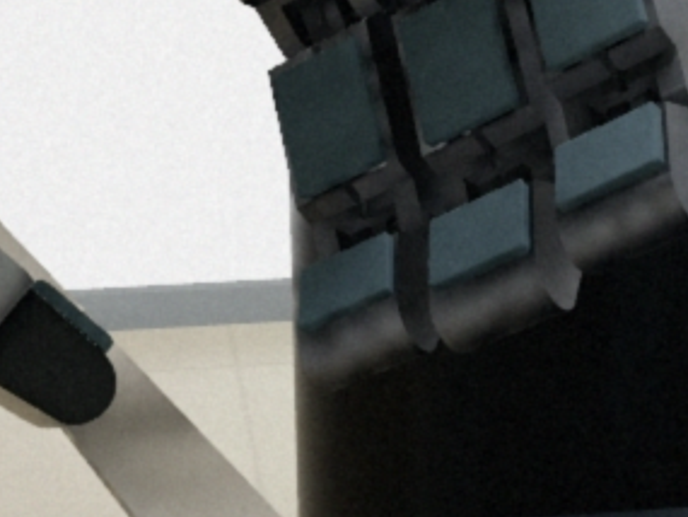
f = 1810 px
Along the camera's viewing axis, the spot at (240, 481) is 34.3 cm out.
Along the camera's viewing axis, the spot at (399, 341) is 35.4 cm out.
Along the camera's viewing axis, the spot at (474, 510) is 54.1 cm out.
